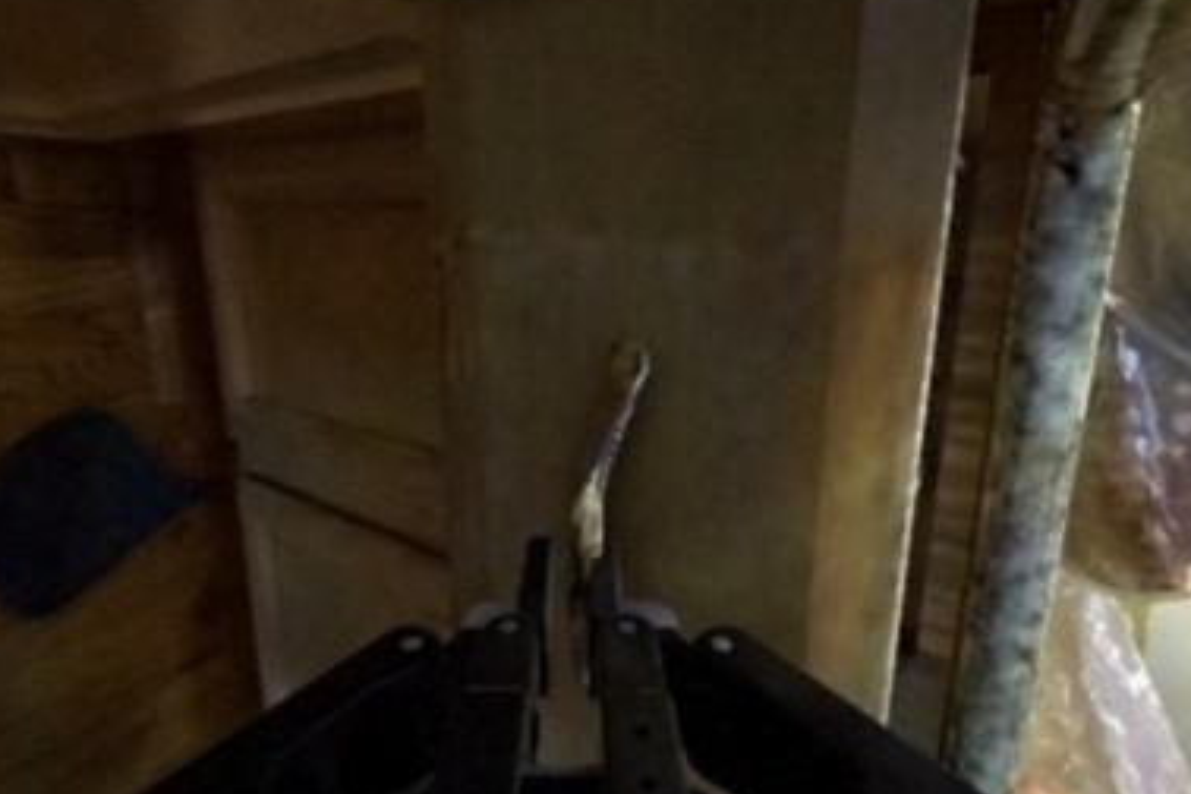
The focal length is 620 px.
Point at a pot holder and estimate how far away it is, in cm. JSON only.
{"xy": [42, 552], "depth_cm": 70.0}
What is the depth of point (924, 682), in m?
0.36
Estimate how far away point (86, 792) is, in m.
0.78
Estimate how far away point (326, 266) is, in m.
0.58
